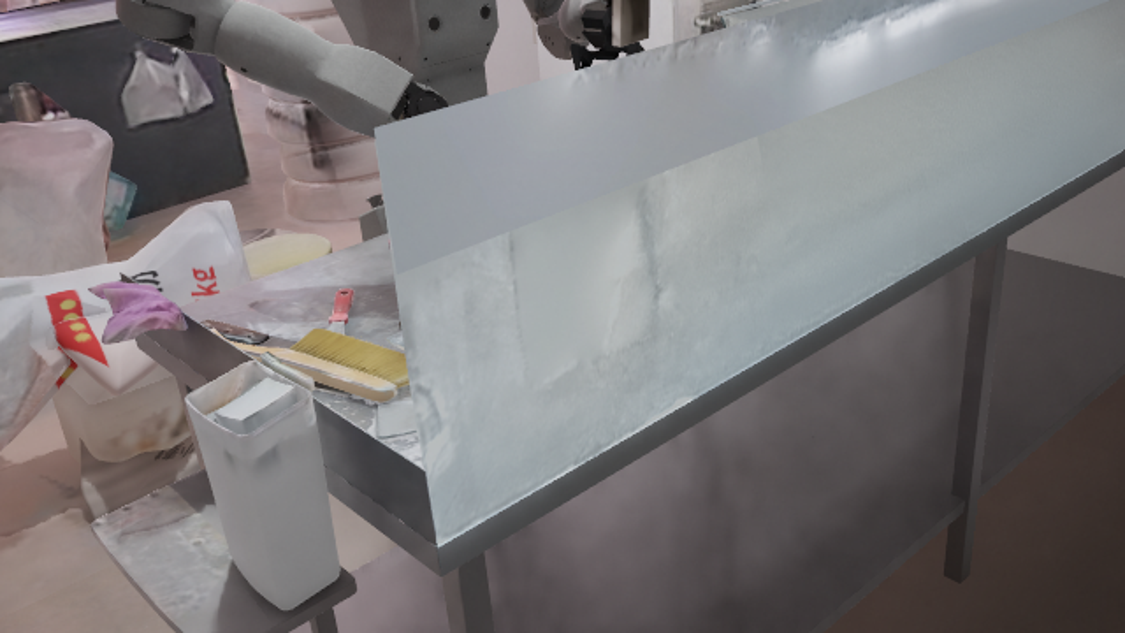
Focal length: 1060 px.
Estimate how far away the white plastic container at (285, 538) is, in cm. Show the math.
Real span ≈ 28.4 cm
Edges: (239, 366), (307, 599)
Span in pixels = √((307 - 239)² + (599 - 366)²) = 243 px
Depth = focal length × real span / span in pixels = 1060 × 28.4 / 243 = 123.9 cm
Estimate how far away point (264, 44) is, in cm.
153.1
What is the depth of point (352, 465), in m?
1.168
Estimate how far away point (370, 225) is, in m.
2.458
